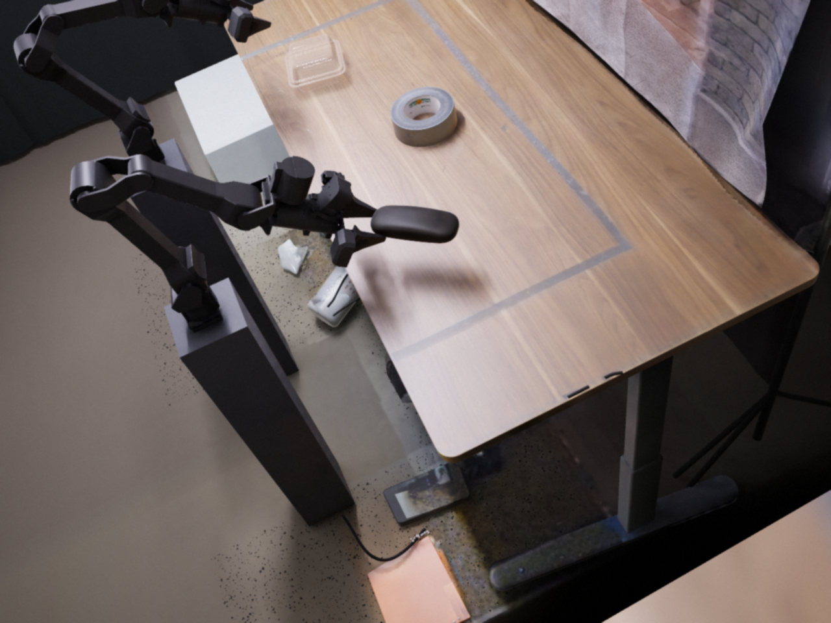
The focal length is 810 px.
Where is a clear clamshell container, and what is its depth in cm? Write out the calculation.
Position in the image: (320, 53)
Opposite edges: (286, 70), (344, 55)
Apparent size = sqrt((344 - 286)**2 + (70 - 55)**2) = 60 px
True size ~ 14.3 cm
Distance from the camera = focal length * true size / apparent size = 810 * 14.3 / 60 = 193.1 cm
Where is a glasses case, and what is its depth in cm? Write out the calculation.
Position in the image: (413, 227)
Opposite edges: (371, 218), (458, 229)
Apparent size = sqrt((458 - 371)**2 + (229 - 218)**2) = 88 px
True size ~ 16.4 cm
Distance from the camera = focal length * true size / apparent size = 810 * 16.4 / 88 = 151.0 cm
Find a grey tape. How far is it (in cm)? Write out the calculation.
Position in the image: (431, 103)
Opposite edges: (392, 124), (455, 109)
Apparent size = sqrt((455 - 392)**2 + (124 - 109)**2) = 65 px
True size ~ 13.7 cm
Distance from the camera = focal length * true size / apparent size = 810 * 13.7 / 65 = 170.7 cm
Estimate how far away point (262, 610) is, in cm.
210.8
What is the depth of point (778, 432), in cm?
213.7
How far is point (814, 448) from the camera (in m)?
2.095
